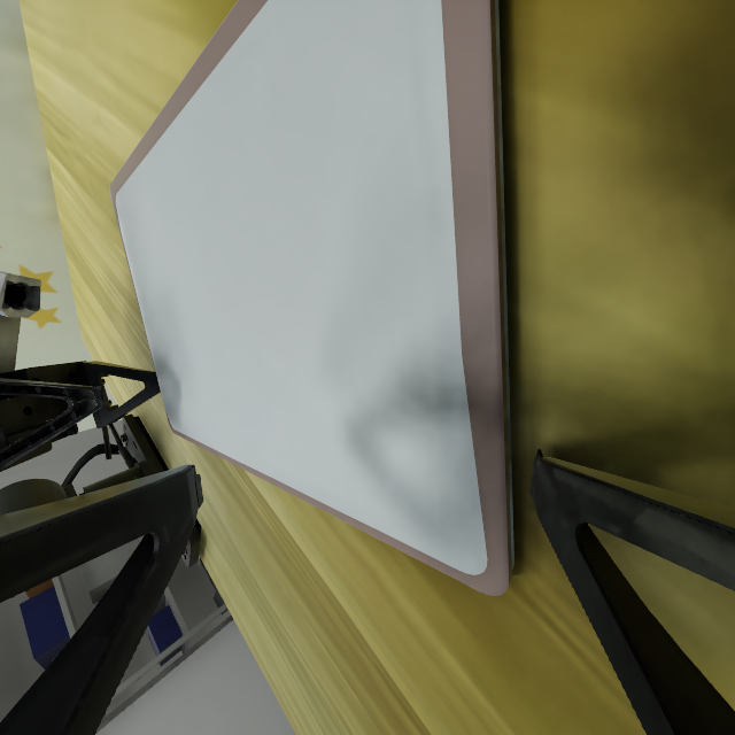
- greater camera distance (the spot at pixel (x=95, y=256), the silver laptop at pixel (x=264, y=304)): The spot at pixel (x=95, y=256).
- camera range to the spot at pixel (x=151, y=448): 0.395 m.
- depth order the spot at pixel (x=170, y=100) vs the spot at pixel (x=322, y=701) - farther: The spot at pixel (x=322, y=701).
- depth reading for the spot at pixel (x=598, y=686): 0.101 m.
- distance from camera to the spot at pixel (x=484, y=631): 0.126 m.
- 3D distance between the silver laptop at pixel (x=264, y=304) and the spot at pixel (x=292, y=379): 0.036 m.
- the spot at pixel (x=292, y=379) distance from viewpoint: 0.144 m.
